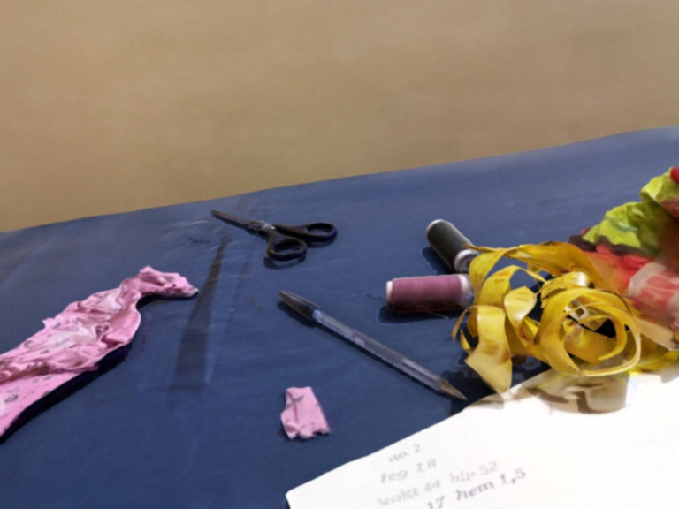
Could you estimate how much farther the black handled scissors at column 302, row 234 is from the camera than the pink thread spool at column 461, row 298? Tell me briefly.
The gap is 11.8 cm.
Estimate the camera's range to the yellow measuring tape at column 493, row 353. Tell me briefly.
It's 29.5 cm away.
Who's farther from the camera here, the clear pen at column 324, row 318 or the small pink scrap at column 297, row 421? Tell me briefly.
Farther: the clear pen
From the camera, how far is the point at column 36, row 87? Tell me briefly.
Around 106.1 cm.
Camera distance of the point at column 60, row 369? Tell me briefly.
39.5 cm.
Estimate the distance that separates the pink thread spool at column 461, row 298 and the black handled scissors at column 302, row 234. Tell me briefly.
I'd say 16.6 cm.
